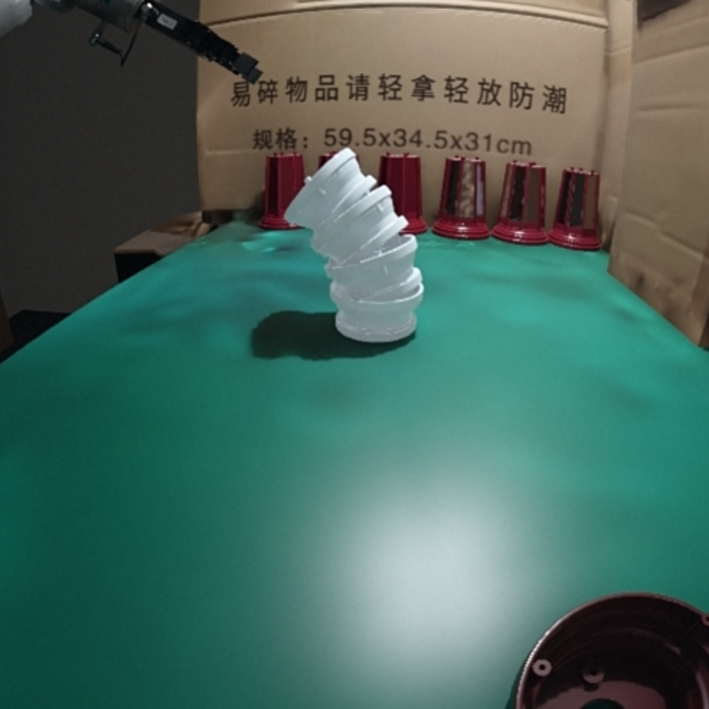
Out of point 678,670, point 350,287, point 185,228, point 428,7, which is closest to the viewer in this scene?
point 678,670

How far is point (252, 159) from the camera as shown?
560mm

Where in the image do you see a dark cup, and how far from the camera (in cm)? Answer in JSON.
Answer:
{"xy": [580, 665], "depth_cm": 8.3}

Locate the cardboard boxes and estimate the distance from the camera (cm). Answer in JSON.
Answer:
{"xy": [699, 97], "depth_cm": 20.3}

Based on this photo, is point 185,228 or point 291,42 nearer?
point 291,42

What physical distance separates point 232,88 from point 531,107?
416 millimetres

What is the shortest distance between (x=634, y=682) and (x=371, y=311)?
21.8 centimetres

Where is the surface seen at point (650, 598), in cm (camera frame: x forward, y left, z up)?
(7.7, -7.2, -6.4)

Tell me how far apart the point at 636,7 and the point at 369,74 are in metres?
0.341

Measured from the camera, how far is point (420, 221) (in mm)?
521

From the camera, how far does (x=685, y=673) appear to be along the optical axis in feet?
0.210

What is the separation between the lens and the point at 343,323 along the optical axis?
0.270 metres

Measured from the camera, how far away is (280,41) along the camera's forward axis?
0.468 m

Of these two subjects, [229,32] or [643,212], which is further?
[229,32]

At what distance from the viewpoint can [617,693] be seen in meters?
0.073

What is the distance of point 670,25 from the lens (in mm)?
209

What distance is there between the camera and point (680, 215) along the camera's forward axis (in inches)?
10.09

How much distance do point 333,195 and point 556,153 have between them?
1.319 feet

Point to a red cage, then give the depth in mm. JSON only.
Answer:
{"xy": [453, 215], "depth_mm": 495}

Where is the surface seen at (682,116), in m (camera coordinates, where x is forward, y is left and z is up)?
(0.231, -0.262, 0.185)
